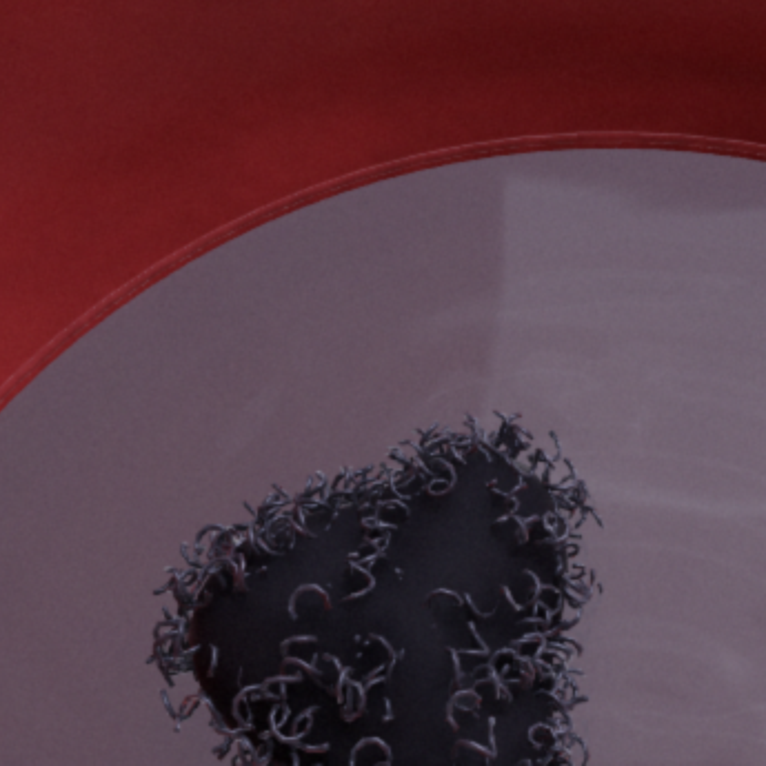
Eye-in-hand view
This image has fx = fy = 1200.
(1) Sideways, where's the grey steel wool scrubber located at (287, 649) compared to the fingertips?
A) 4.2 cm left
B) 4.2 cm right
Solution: A)
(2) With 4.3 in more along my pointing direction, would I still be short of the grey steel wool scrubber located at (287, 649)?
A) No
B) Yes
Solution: A)
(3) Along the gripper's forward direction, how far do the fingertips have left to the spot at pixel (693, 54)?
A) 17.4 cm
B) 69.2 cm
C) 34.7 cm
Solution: A)
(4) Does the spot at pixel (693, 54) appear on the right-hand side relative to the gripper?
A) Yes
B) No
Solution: A)
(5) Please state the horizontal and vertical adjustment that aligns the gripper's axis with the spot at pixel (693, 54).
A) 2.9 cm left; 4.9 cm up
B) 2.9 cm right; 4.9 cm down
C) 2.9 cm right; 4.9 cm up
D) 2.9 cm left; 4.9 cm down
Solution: C)
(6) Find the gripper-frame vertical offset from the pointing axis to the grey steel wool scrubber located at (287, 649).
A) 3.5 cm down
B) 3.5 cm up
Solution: A)
